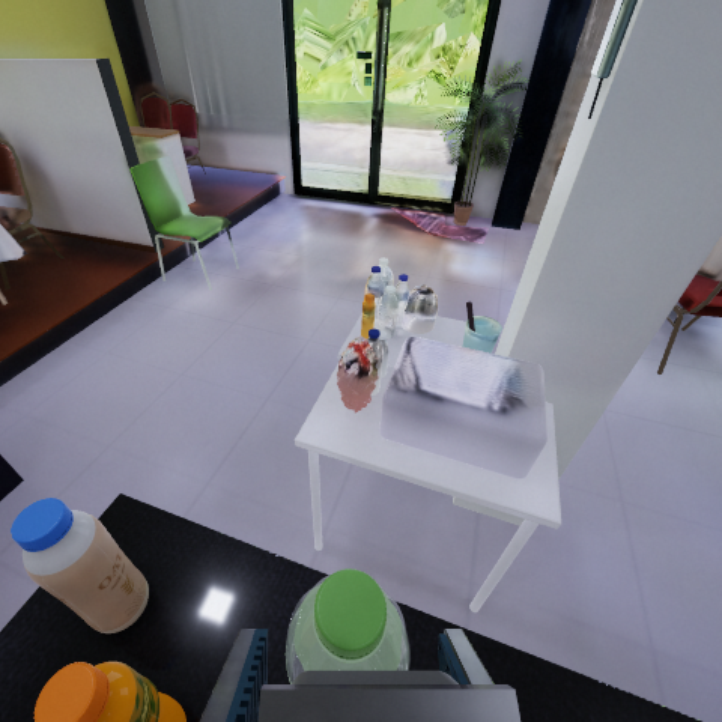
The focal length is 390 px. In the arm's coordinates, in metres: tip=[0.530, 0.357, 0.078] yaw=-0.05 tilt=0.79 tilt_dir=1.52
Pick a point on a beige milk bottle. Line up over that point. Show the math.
Beige milk bottle: at (98, 584)
Spot straight below the gripper: (346, 709)
Offset right in the image: about -0.187 m
Offset up in the image: about 0.087 m
Image right, in the arm's axes = (cos(yaw), sin(yaw)) = (cos(-0.05), sin(-0.05)) = (0.999, -0.050)
Image up, in the arm's axes = (-sin(yaw), cos(yaw)) = (0.050, 0.999)
Move = offset right * image right + offset up * image up = -0.187 * (0.999, -0.050) + 0.087 * (0.050, 0.999) = (-0.182, 0.096) m
Goal = tip + move = (0.530, 0.357) + (-0.182, 0.096) = (0.348, 0.453) m
Length of the move = sqrt((-0.182)^2 + 0.096^2) = 0.206 m
Lined up before the move (within 0.02 m)? 0.206 >= 0.02, so no
